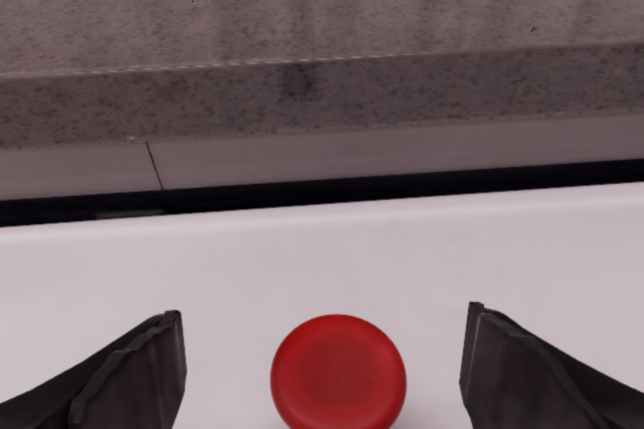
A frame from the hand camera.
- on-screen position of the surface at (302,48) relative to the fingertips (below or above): above
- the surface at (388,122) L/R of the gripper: right
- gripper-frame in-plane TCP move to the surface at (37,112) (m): 0.13 left / 0.05 up
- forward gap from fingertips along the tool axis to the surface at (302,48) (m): 0.12
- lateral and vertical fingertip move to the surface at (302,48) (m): 0.01 left / 0.08 up
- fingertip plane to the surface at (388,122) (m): 0.13
